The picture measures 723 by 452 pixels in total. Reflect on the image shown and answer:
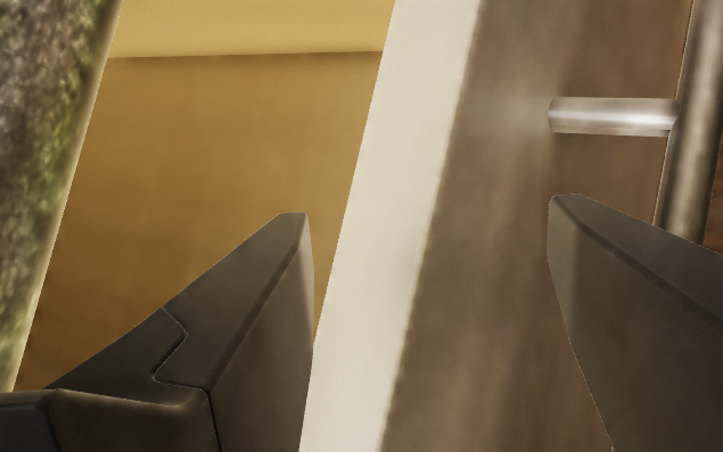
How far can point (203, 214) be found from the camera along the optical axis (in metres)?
0.33

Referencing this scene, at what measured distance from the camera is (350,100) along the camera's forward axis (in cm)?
29.6

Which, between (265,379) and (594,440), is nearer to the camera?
(265,379)

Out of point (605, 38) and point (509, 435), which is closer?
point (509, 435)

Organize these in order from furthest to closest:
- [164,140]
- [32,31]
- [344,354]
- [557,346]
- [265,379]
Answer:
[164,140], [557,346], [32,31], [344,354], [265,379]

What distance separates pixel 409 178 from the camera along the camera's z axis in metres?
0.13

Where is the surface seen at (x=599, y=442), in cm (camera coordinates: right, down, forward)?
(6.9, 6.2, 22.1)

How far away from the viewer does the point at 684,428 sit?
0.246 feet

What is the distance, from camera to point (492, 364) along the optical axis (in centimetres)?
15.6

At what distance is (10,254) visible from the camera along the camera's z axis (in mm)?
156

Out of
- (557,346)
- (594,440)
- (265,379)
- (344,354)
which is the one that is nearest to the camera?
(265,379)

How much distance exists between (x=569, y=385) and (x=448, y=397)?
65 mm

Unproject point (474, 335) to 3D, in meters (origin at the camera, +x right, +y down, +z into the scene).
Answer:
(0.022, 0.021, 0.148)

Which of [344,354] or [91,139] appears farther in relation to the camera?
[91,139]

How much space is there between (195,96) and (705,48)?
0.804 ft

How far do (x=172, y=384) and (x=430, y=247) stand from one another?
74 mm

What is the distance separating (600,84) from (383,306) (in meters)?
0.09

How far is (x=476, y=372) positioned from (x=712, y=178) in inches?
2.30

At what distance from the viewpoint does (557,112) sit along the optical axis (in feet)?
0.54

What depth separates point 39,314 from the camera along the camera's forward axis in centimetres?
37.2

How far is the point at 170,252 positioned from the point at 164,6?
102mm

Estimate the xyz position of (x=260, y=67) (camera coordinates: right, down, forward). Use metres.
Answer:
(-0.043, -0.068, 0.328)

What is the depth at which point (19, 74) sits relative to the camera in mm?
153
